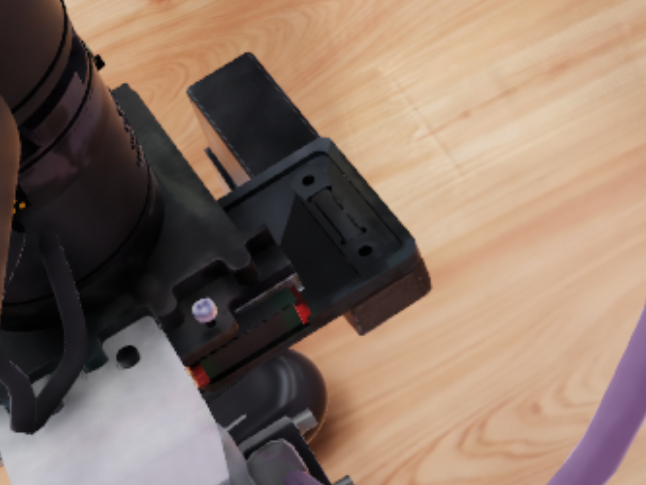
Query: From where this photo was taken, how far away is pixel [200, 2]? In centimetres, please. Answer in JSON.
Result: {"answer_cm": 74.7}
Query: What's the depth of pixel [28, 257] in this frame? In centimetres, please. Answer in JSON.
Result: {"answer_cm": 39.8}
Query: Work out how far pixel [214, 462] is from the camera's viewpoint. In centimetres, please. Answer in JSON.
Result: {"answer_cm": 36.9}
